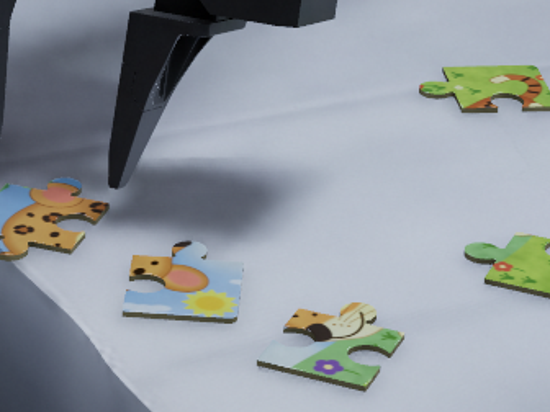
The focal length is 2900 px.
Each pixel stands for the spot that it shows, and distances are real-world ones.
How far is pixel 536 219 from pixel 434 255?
0.052 meters

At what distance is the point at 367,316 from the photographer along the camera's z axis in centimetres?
102.5

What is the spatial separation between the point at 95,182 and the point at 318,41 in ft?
0.546

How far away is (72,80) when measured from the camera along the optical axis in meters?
1.195

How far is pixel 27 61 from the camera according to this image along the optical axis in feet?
3.969

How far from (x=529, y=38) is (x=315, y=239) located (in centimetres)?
21.6

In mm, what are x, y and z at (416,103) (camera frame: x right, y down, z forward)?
(58, -42, 1191)

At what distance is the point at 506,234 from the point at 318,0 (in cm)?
11.9

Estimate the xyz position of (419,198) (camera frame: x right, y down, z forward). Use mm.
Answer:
(56, -3, 1115)

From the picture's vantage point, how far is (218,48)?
1.231 meters

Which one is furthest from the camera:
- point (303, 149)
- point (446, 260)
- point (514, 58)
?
point (514, 58)

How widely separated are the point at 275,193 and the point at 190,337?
117mm

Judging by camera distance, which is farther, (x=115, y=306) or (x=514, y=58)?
(x=514, y=58)

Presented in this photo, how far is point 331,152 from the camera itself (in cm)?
114.7

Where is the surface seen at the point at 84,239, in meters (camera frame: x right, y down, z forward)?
(-0.071, 0.012, 1.072)

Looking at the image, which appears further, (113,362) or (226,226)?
(226,226)

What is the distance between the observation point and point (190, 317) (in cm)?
102.0

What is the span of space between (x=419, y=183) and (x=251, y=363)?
0.157 meters

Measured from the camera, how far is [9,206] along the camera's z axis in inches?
42.75

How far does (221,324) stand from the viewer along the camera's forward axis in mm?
1021

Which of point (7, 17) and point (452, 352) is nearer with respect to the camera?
point (452, 352)

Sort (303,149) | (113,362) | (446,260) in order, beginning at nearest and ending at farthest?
1. (113,362)
2. (446,260)
3. (303,149)

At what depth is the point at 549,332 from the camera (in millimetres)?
1027
